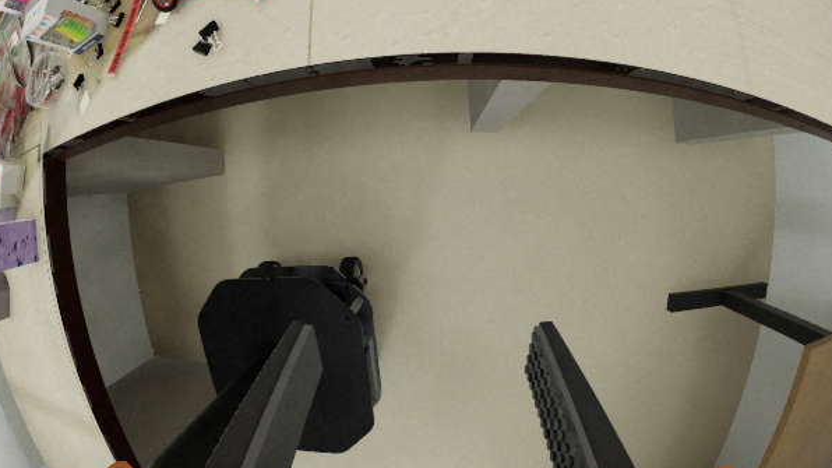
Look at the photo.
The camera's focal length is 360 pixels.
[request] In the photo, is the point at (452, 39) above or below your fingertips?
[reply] Above
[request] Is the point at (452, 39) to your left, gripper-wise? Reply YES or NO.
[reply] NO
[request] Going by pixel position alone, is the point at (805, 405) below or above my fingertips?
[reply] Below
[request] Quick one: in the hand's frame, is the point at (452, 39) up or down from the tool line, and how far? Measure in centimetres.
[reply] 15 centimetres up
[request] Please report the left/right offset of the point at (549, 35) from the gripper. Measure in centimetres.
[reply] 14 centimetres to the right
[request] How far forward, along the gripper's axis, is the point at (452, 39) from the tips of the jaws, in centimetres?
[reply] About 30 centimetres
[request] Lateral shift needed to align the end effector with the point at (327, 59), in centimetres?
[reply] 11 centimetres to the left
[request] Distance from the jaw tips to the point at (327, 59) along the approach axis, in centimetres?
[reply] About 30 centimetres
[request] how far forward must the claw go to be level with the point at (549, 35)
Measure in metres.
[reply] About 0.30 metres
